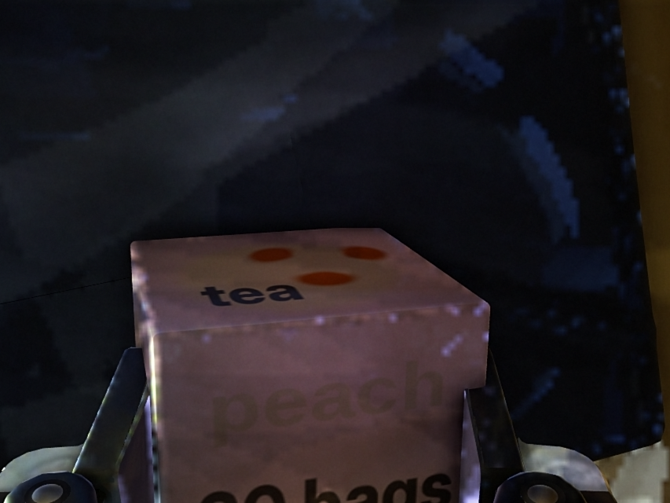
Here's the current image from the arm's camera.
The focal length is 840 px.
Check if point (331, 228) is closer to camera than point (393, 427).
Nope.
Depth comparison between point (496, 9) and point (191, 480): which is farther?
Point (496, 9).
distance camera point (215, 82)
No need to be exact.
17 centimeters.
